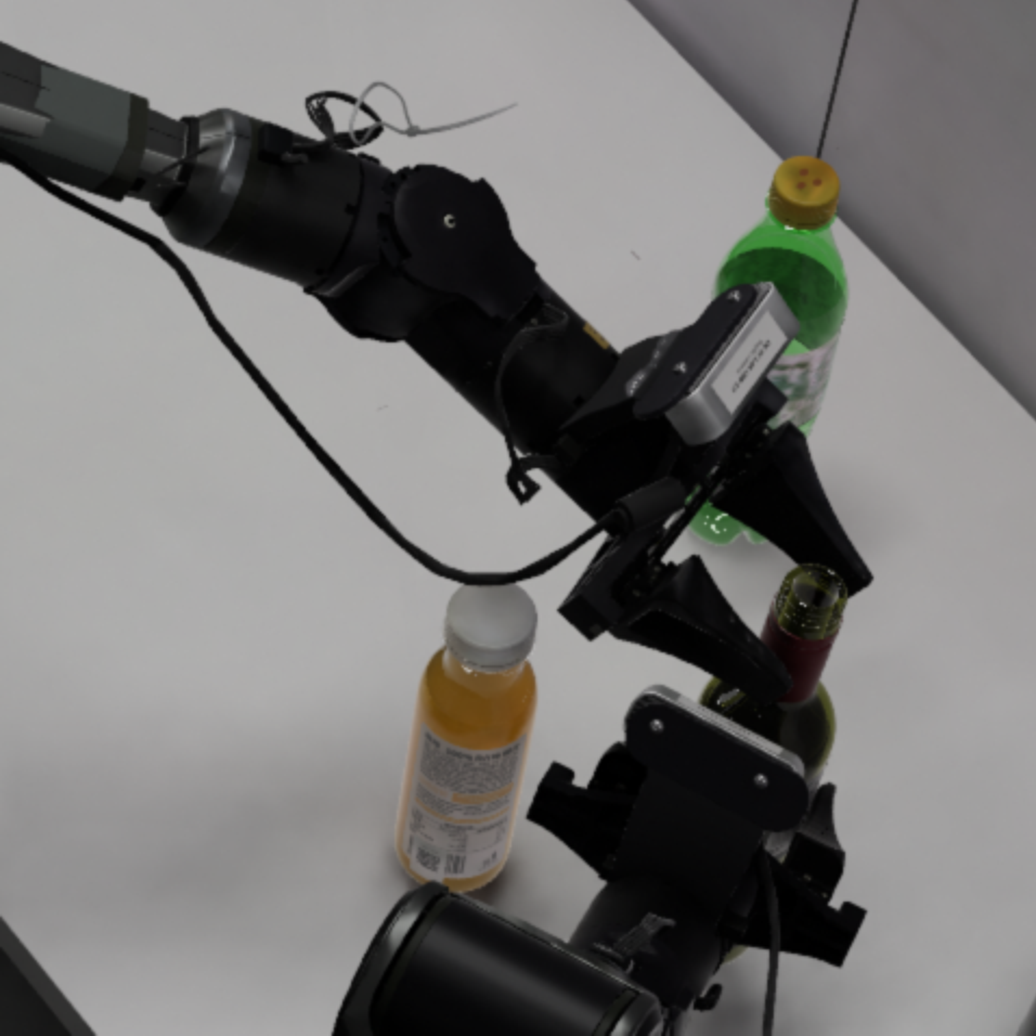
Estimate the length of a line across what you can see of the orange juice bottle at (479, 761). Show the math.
Actual size ≈ 5.2 cm
Edges: (407, 749), (526, 769)
Size in the image = √((526 - 407)² + (769 - 749)²) = 121 px
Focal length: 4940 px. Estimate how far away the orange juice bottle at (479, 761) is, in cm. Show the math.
Depth = focal length · actual size / size in the image = 4940 · 5.2 / 121 = 212.3 cm
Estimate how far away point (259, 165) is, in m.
1.938
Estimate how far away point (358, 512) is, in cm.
233.5
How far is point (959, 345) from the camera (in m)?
2.453
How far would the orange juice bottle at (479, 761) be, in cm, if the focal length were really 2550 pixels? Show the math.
Depth = focal length · actual size / size in the image = 2550 · 5.2 / 121 = 109.6 cm
